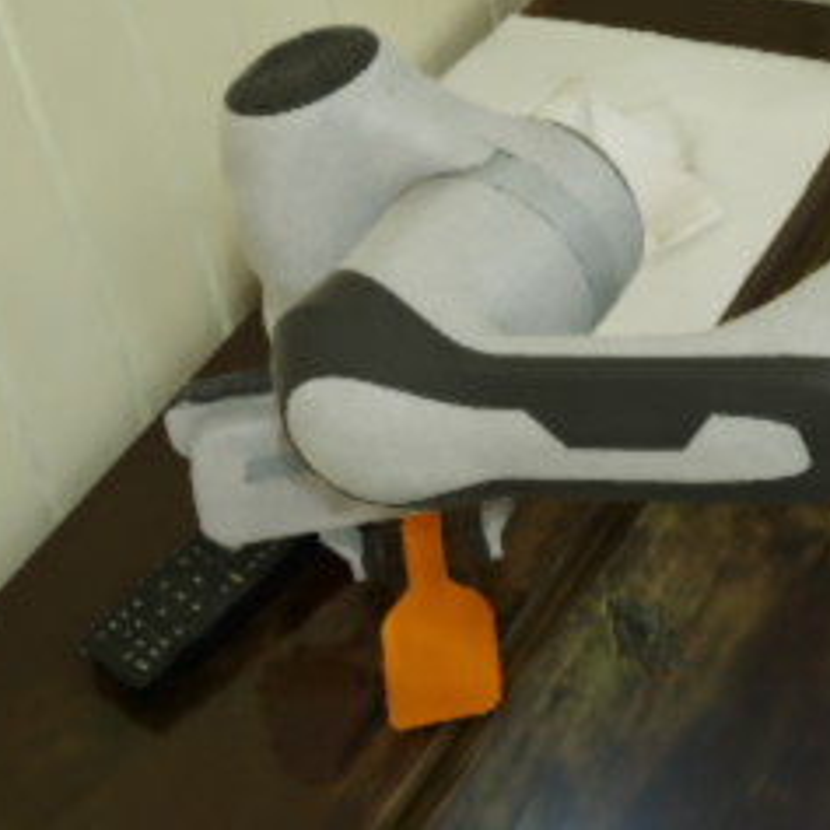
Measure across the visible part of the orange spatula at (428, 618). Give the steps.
Actual size ~ 5.3 cm
Endpoints: (382, 624), (490, 612)
Apparent size = sqrt((490 - 382)**2 + (624 - 612)**2) = 109 px
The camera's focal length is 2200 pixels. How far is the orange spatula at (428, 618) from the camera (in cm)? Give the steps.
Distance from the camera = focal length * actual size / apparent size = 2200 * 5.3 / 109 = 107.0 cm
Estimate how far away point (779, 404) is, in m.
0.738
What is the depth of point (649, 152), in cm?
129.3
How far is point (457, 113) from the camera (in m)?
0.889
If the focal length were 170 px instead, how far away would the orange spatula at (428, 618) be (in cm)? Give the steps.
Distance from the camera = focal length * actual size / apparent size = 170 * 5.3 / 109 = 8.3 cm
